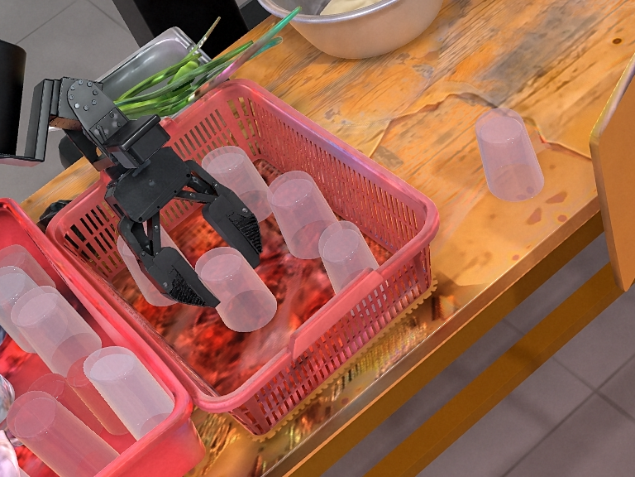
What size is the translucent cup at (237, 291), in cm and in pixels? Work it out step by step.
Actual size ≈ 10.3 cm
Edge pixels: (209, 250), (261, 327)
Apparent size = √((261 − 209)² + (327 − 250)²) = 93 px
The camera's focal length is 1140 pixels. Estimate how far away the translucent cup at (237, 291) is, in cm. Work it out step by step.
Distance = focal length × actual size ÷ apparent size = 1140 × 10.3 ÷ 93 = 126.3 cm
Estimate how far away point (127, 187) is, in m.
1.154
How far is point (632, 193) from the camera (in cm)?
108.2
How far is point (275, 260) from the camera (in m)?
1.299
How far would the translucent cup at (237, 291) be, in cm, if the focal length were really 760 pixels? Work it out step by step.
Distance = focal length × actual size ÷ apparent size = 760 × 10.3 ÷ 93 = 84.2 cm
